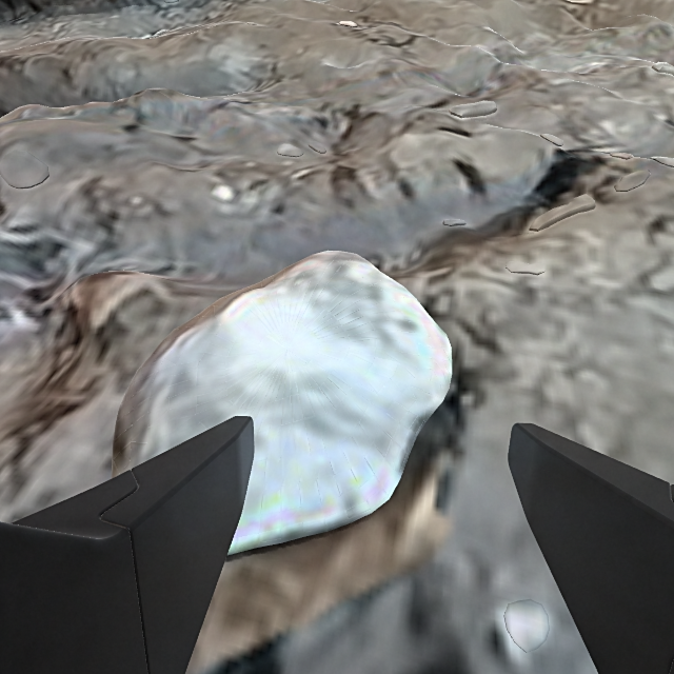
Depth order question: does the spot at pixel x=236, y=313 come after the spot at pixel x=578, y=183 going away from the camera? (Y/N) N
Is the spot at pixel x=111, y=222 in front of the spot at pixel x=522, y=67, as seen from the camera? (Y/N) Y
How far does the spot at pixel x=580, y=522 lie from the point of view of this shot? I need it in inches. approximately 3.1 in
From where this photo was taken, how far away is the spot at pixel x=11, y=574? I need it in inches. approximately 1.5 in
